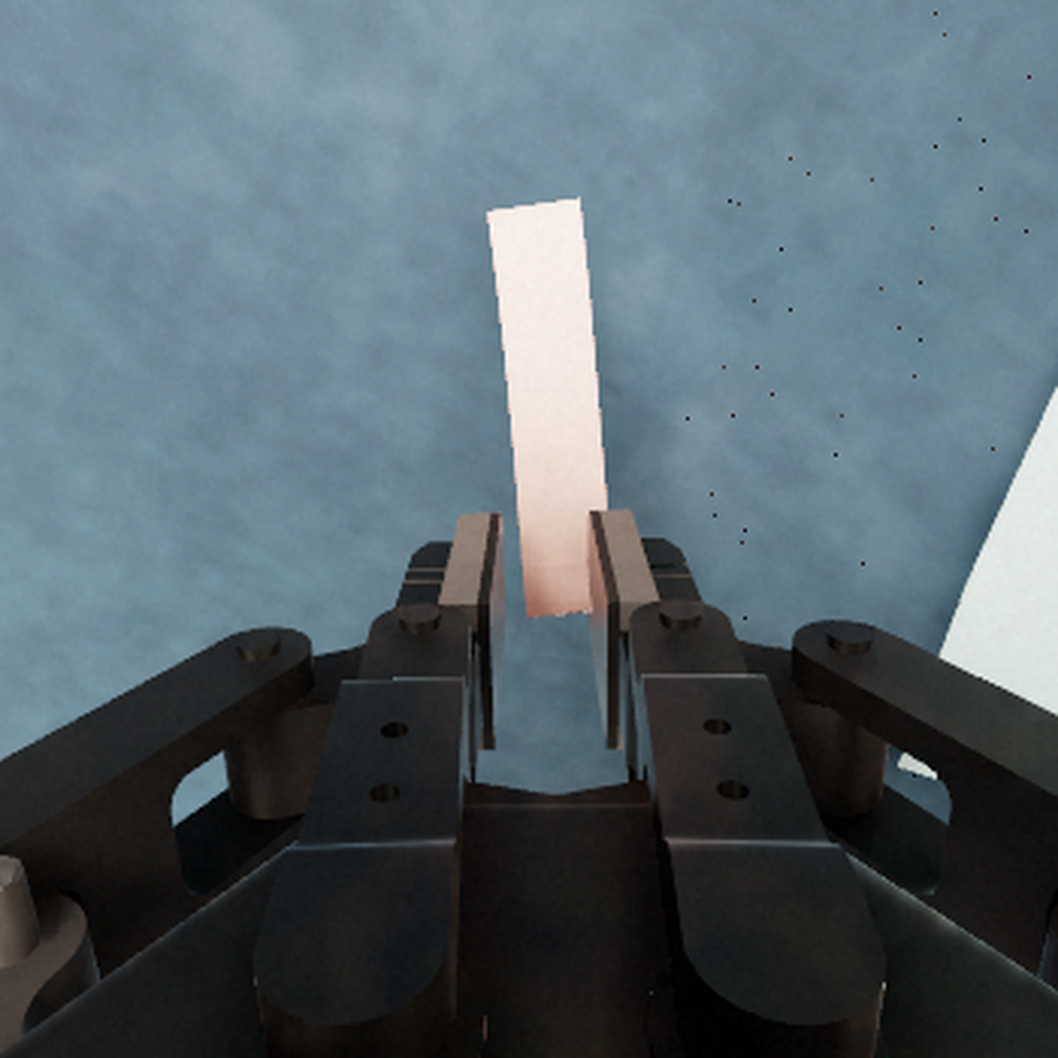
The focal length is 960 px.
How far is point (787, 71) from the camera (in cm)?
19.2
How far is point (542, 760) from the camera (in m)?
0.235
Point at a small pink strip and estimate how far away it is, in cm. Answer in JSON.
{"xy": [563, 367], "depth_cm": 16.0}
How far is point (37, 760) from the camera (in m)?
0.092
